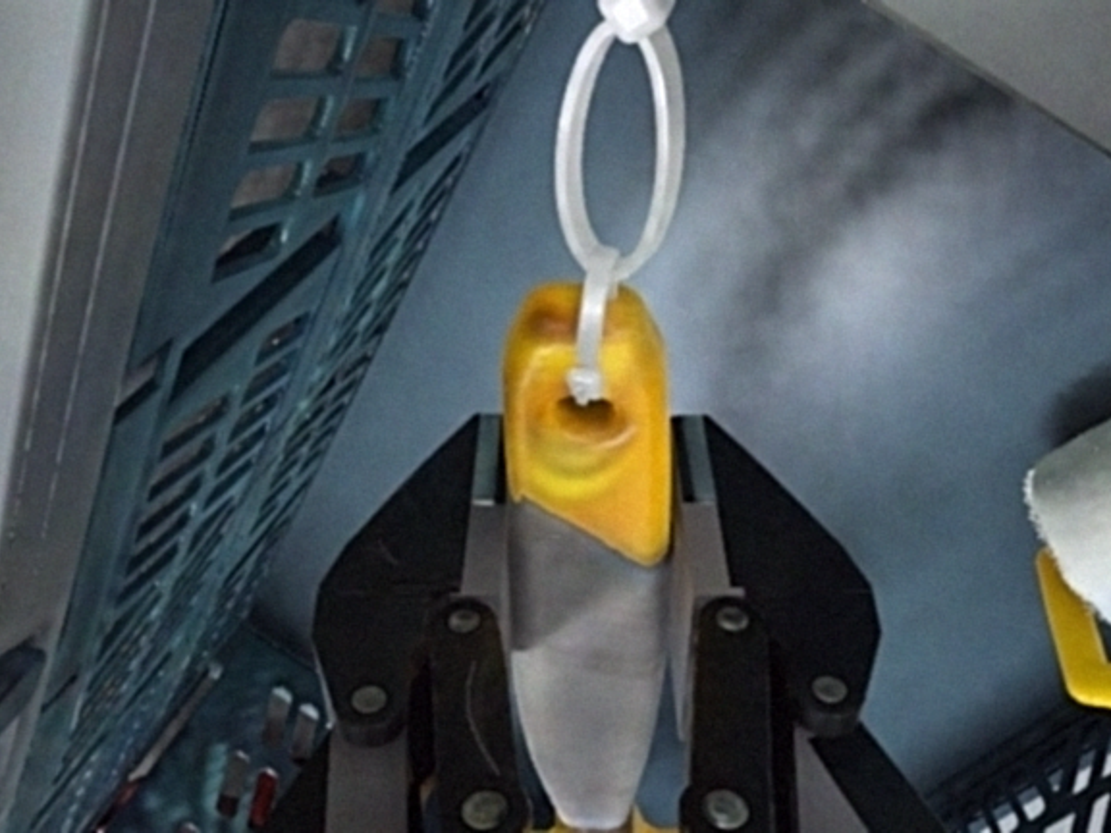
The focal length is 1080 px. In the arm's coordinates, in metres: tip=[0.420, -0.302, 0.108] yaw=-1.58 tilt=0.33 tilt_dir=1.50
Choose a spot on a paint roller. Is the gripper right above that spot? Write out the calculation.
Paint roller: at (1106, 510)
Where the gripper would land: (700, 278)
Gap right in the image ≈ 0.080 m
Gap up in the image ≈ -0.016 m
Image right, in the arm's axes = (cos(yaw), sin(yaw)) = (cos(-1.58), sin(-1.58)) = (-0.009, -1.000)
Image up, in the arm's axes = (-sin(yaw), cos(yaw)) = (1.000, -0.009)
Move = gap right × image right + gap up × image up = 0.080 × (-0.009, -1.000) + (-0.016) × (1.000, -0.009) = (-0.017, -0.080) m
Target = tip + move = (0.420, -0.302) + (-0.017, -0.080) = (0.403, -0.382) m
Distance to move = √((-0.017)² + (-0.080)²) = 0.082 m
Lined up (within 0.02 m)? 0.082 ≥ 0.02, so no
